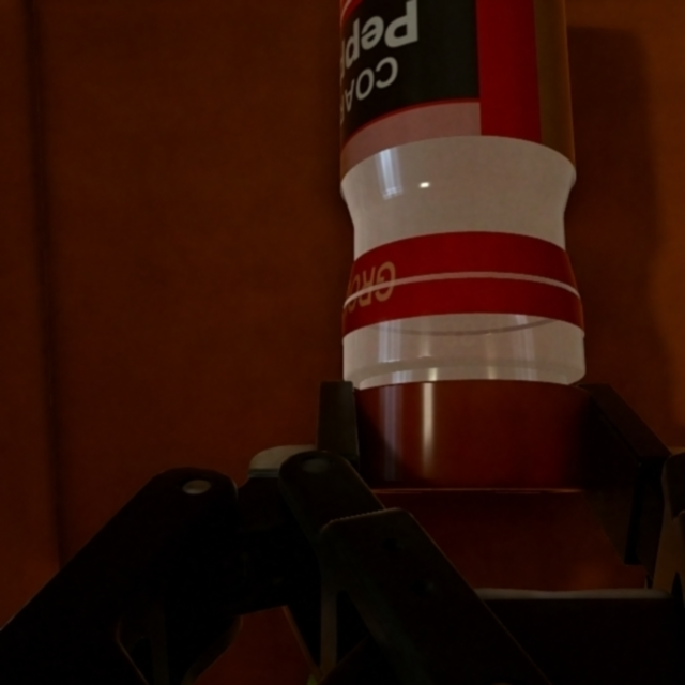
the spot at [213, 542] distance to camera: 114 mm
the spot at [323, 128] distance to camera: 211 mm
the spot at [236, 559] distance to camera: 118 mm
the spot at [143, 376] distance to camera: 197 mm
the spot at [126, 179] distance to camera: 208 mm
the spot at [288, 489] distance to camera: 117 mm
